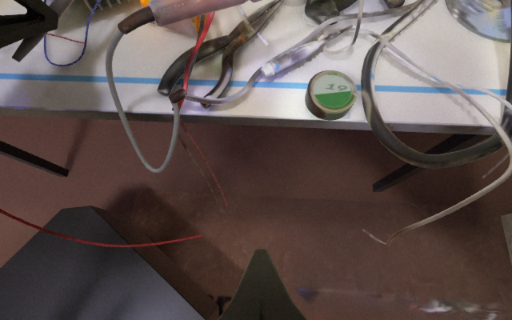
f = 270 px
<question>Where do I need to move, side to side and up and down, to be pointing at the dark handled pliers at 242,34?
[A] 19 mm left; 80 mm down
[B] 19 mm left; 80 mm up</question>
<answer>[B]</answer>
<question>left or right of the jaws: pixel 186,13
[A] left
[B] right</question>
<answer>[A]</answer>
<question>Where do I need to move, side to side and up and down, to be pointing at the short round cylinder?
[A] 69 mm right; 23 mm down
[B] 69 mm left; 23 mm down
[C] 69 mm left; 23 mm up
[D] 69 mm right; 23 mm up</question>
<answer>[D]</answer>
